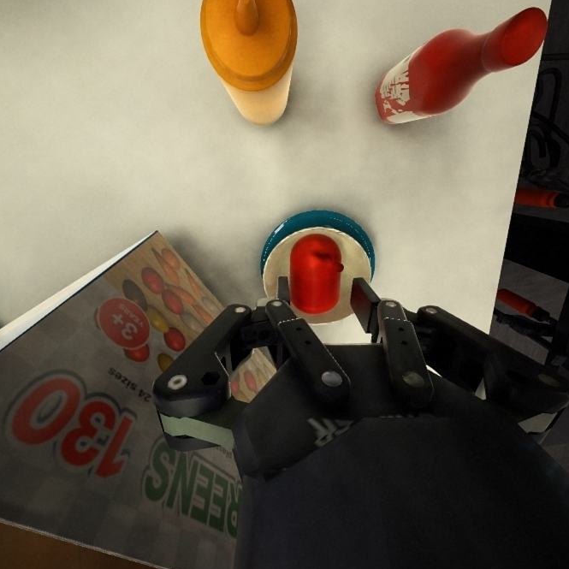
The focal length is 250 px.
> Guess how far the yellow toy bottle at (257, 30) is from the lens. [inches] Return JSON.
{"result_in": 3.5}
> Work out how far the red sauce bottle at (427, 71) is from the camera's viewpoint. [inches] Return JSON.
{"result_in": 4.5}
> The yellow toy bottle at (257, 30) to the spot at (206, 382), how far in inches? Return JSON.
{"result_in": 4.9}
